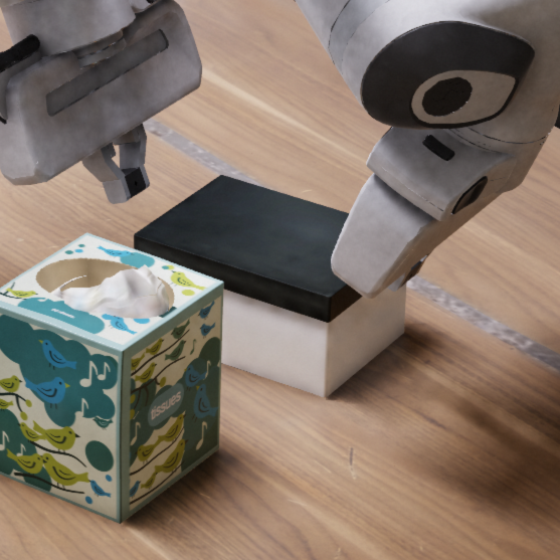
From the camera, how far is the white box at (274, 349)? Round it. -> roughly 2.0 metres
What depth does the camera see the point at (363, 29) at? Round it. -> roughly 1.8 metres
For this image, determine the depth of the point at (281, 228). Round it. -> roughly 2.1 metres
